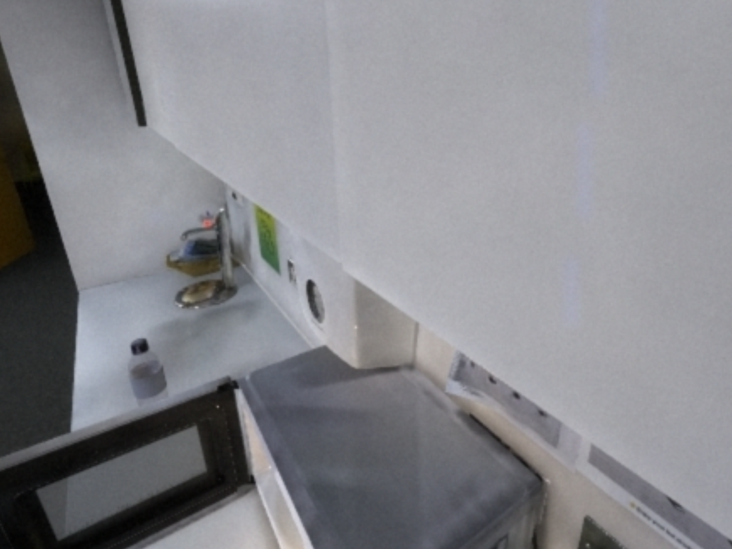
Out of the water bottle near (143, 376) and the surface at (460, 492), closest to the camera is the surface at (460, 492).
For the surface at (189, 393) versus the surface at (140, 342), closer to the camera is the surface at (189, 393).
In camera coordinates, the surface at (101, 361) has a depth of 126.1 cm.
